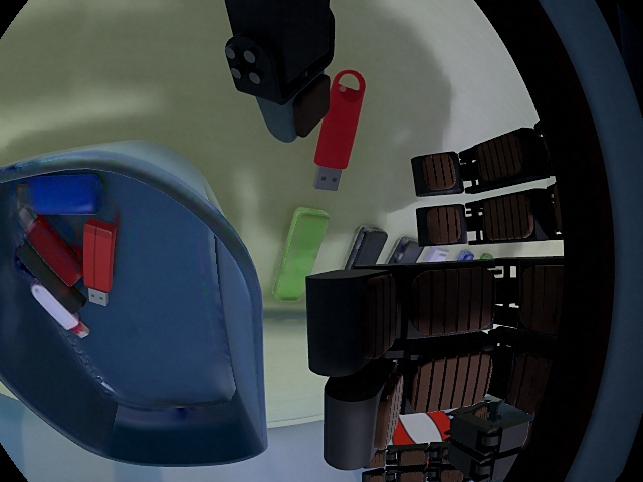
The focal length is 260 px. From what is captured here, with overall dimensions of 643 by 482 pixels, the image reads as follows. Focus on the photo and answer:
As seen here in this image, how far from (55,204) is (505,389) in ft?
0.652

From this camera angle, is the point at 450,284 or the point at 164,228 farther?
the point at 164,228

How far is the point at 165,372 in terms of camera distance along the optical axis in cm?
16.4

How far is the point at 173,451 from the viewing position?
0.154 m

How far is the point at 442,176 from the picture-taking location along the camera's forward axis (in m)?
0.113

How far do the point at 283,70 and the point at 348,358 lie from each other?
0.070 meters

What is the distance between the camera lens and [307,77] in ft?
0.232

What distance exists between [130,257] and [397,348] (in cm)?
13.3

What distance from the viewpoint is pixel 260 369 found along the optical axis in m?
0.093

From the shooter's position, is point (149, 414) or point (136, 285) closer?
point (136, 285)

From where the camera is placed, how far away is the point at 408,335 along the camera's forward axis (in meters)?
0.066

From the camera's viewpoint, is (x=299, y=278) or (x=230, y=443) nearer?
(x=299, y=278)

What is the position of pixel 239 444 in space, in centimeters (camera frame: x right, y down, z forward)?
(-7.2, 17.8, 17.3)

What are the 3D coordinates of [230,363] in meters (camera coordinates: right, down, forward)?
(-0.070, 0.093, 0.177)

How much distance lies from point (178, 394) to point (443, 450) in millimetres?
261

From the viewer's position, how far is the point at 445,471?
169 mm

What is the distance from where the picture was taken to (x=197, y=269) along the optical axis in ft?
0.432
